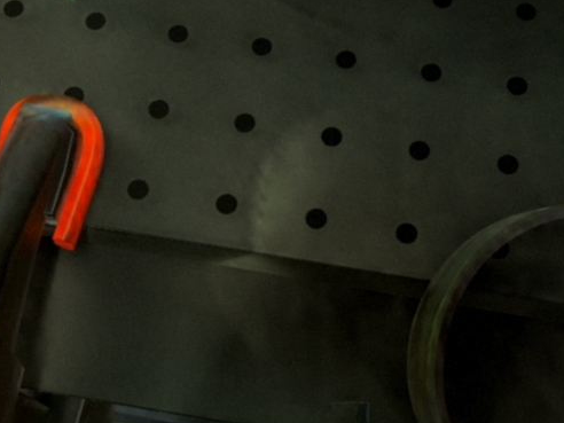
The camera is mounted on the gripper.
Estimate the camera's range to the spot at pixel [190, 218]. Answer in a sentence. The spot at pixel [190, 218] has a depth from the camera of 24.9 cm.
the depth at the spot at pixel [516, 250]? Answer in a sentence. The range from the camera to the spot at pixel [516, 250] is 24.4 cm.
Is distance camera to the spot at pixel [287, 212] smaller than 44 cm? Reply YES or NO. YES
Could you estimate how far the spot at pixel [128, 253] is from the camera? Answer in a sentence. The spot at pixel [128, 253] is at a depth of 25.9 cm.
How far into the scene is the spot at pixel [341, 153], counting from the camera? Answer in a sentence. In this image, the depth of the spot at pixel [341, 153] is roughly 25.5 cm.
